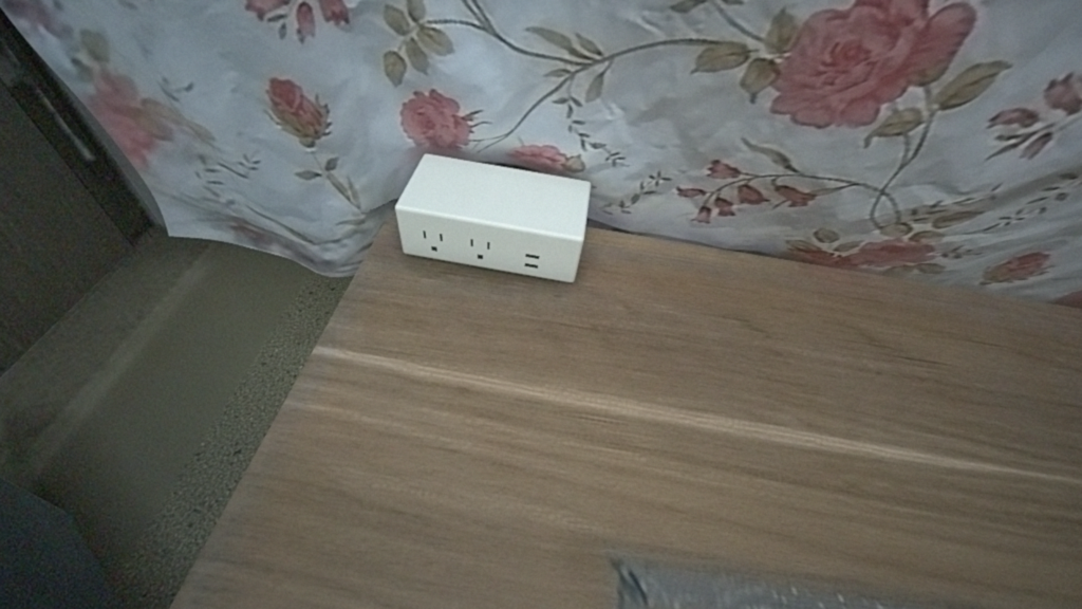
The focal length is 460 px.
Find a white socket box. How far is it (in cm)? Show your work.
Position in the image: (459, 211)
Opposite edges: (398, 201), (584, 232)
Span in pixels = sqrt((584 - 398)^2 + (232 - 201)^2) = 189 px
Physical span: about 13.6 cm
Distance = focal length * physical span / span in pixels = 460 * 13.6 / 189 = 33.1 cm
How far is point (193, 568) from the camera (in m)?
0.224
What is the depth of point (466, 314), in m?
0.337
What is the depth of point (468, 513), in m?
0.252
